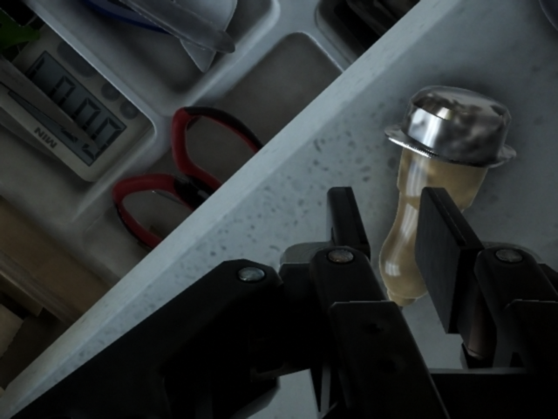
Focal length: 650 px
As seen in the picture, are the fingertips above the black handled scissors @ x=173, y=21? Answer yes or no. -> No.
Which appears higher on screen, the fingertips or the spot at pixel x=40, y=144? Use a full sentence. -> In the image, the spot at pixel x=40, y=144 appears higher than the fingertips.
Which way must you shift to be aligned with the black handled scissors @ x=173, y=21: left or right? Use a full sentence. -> Horizontally, the black handled scissors @ x=173, y=21 is offset from the gripper to the left.
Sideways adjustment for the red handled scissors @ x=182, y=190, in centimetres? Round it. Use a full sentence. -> The TCP must translate sideways to align with the red handled scissors @ x=182, y=190, by 8 cm to the left.
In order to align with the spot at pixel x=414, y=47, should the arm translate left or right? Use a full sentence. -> For alignment with the spot at pixel x=414, y=47, the direction of travel is right.
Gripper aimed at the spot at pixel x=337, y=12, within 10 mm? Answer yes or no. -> no
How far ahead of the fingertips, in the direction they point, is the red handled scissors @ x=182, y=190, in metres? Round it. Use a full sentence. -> The red handled scissors @ x=182, y=190 lies ahead of the gripper tips, along the gripper axis, by 0.18 m.
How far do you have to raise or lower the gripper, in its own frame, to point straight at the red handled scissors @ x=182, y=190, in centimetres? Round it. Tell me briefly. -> It's 6 cm down in the gripper's frame.
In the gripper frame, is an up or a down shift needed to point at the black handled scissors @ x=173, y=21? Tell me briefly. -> Move the gripper up.
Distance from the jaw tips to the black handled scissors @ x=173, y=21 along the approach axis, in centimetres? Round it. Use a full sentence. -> Projected onto the approach axis, the distance from the fingertips to the black handled scissors @ x=173, y=21 comes to 19 cm.
